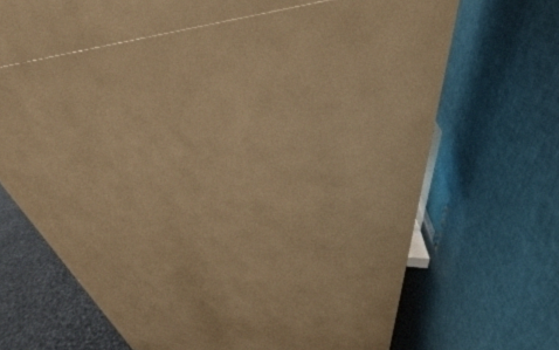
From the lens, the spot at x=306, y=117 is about twenty-nine centimetres away.
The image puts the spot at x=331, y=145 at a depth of thirty centimetres.
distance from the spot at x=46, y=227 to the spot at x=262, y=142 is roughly fifty centimetres
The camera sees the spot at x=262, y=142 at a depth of thirty-one centimetres.
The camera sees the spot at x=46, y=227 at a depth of forty-eight centimetres.
